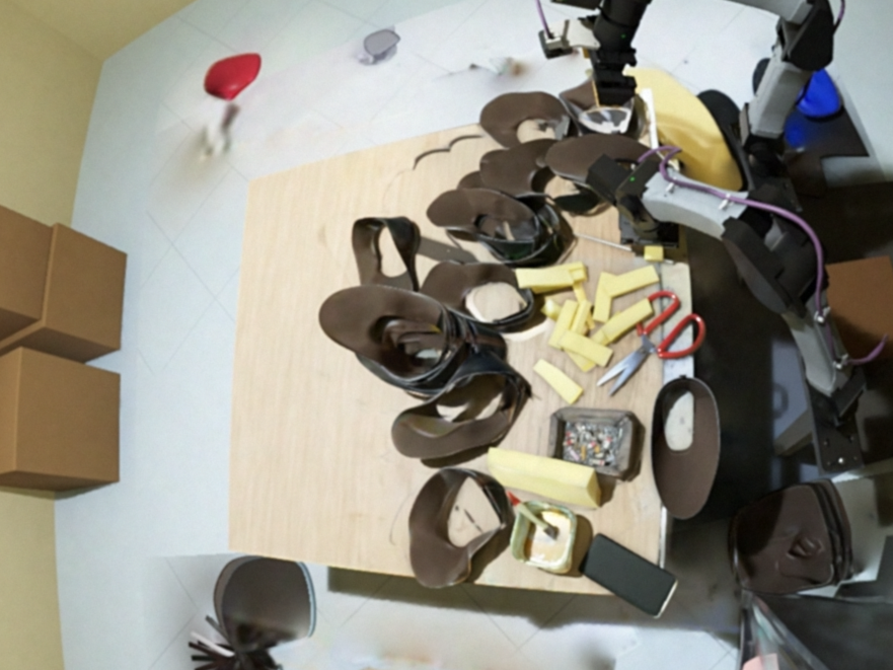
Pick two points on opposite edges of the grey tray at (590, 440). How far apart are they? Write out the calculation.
Actual size ≈ 16.1 cm
Edges: (548, 435), (642, 448)
Size in pixels = √((642 − 548)² + (448 − 435)²) = 95 px
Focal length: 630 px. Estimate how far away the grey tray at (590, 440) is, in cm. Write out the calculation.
Distance = focal length × actual size ÷ size in pixels = 630 × 16.1 ÷ 95 = 106.8 cm
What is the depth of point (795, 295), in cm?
62.7
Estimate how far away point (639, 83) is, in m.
1.591
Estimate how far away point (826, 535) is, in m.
1.214
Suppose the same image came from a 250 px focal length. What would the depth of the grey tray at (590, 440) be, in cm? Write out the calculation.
Distance = focal length × actual size ÷ size in pixels = 250 × 16.1 ÷ 95 = 42.4 cm
